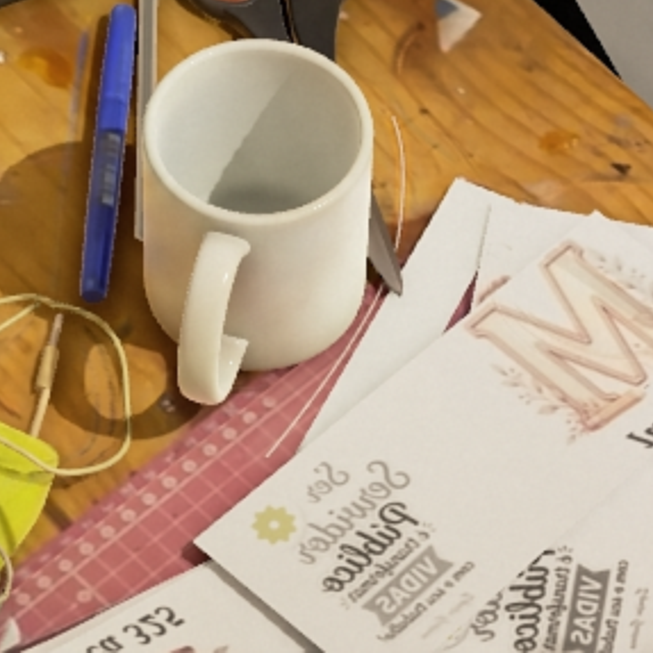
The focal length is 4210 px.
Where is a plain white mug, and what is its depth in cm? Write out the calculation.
Position in the image: (221, 121)
Edges: (257, 38), (257, 370)
Span in the image = 370 − 38 = 332 px
Real span ≈ 12.4 cm
Distance from the camera = focal length × real span / span in the image = 4210 × 12.4 / 332 = 157.2 cm
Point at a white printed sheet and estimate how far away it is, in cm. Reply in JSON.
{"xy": [358, 519], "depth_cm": 150.9}
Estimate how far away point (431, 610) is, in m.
1.485
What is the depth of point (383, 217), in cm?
160.3
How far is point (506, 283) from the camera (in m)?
1.572
